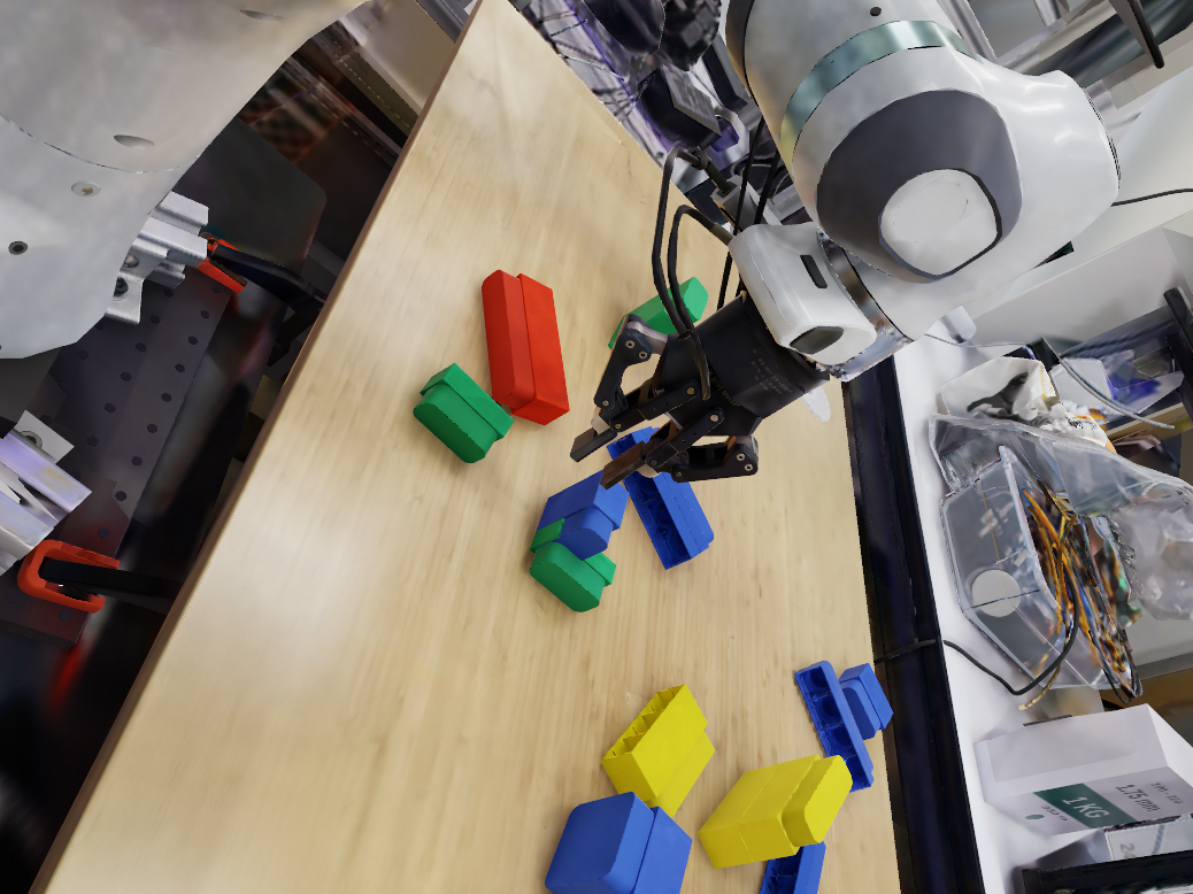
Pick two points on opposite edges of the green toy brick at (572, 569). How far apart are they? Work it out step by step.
Physical size: about 6.9 cm
Edges: (534, 535), (601, 595)
Apparent size = sqrt((601 - 534)^2 + (595 - 535)^2) = 90 px
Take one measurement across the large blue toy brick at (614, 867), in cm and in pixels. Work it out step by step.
Physical size: about 8.3 cm
Edges: (555, 853), (681, 883)
Apparent size = sqrt((681 - 555)^2 + (883 - 853)^2) = 130 px
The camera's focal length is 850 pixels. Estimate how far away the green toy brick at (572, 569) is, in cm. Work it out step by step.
Distance = focal length * physical size / apparent size = 850 * 6.9 / 90 = 65.2 cm
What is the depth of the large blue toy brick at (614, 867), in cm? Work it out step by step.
Distance = focal length * physical size / apparent size = 850 * 8.3 / 130 = 54.3 cm
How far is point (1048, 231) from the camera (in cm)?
42.6
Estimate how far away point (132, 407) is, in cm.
52.5
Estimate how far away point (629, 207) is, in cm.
103.3
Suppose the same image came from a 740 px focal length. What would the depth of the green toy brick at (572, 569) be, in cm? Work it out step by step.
Distance = focal length * physical size / apparent size = 740 * 6.9 / 90 = 56.7 cm
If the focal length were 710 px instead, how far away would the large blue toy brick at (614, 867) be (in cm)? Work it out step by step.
Distance = focal length * physical size / apparent size = 710 * 8.3 / 130 = 45.3 cm
